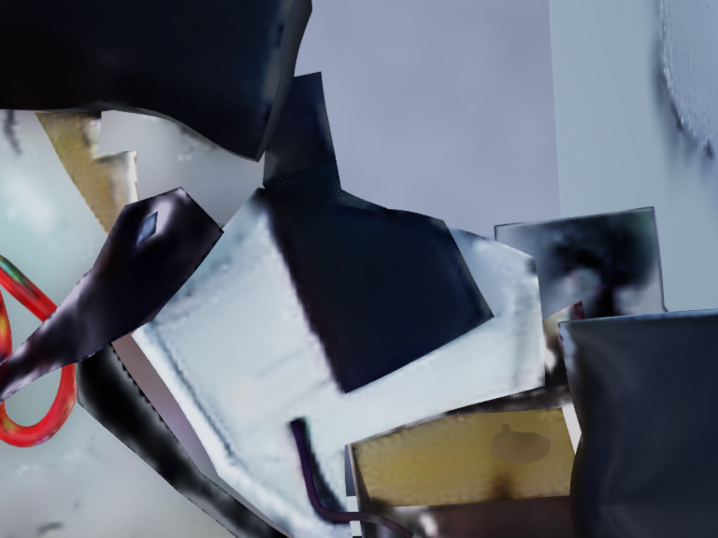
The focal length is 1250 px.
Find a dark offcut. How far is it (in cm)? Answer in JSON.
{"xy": [425, 311], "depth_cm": 66.1}
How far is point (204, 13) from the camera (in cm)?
61.3
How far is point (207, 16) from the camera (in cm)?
61.4
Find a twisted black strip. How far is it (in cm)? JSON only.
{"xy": [76, 329], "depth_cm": 64.5}
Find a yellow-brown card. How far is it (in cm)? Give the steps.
Position in the image: (468, 469)
Edges: (359, 466), (573, 451)
Apparent span = √((573 − 359)² + (466 − 451)²) = 215 px
Actual span ≈ 11.6 cm
Depth = focal length × actual span ÷ apparent span = 1250 × 11.6 ÷ 215 = 67.4 cm
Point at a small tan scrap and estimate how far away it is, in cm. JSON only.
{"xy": [107, 191], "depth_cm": 66.6}
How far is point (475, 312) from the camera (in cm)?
65.0
